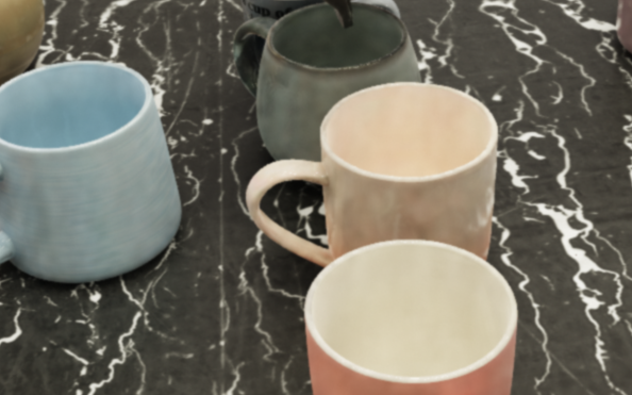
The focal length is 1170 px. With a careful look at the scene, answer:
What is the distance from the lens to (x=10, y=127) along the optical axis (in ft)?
2.137

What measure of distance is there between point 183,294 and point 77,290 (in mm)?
59

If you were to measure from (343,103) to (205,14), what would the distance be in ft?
0.991

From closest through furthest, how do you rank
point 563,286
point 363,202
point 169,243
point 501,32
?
point 363,202 → point 563,286 → point 169,243 → point 501,32

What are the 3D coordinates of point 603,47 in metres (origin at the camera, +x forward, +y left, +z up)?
(0.807, -0.198, 0.103)

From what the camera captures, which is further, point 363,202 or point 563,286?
point 563,286

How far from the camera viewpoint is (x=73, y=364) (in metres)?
0.585

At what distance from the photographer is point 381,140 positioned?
2.066ft

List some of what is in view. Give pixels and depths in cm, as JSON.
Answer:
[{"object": "blue cup", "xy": [99, 146], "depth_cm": 58.9}, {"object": "peach cup", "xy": [437, 183], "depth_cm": 54.8}]

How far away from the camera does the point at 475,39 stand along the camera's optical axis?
2.701 feet

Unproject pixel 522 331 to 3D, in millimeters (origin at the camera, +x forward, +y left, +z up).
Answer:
(588, -104, -67)

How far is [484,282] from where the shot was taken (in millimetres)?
476

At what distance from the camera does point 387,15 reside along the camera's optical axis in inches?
26.68

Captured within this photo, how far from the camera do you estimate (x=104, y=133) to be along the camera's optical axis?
68.5cm

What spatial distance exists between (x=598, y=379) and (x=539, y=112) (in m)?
0.234

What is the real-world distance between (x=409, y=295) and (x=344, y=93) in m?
0.167

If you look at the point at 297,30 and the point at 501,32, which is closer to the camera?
the point at 297,30

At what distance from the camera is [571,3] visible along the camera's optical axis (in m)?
0.859
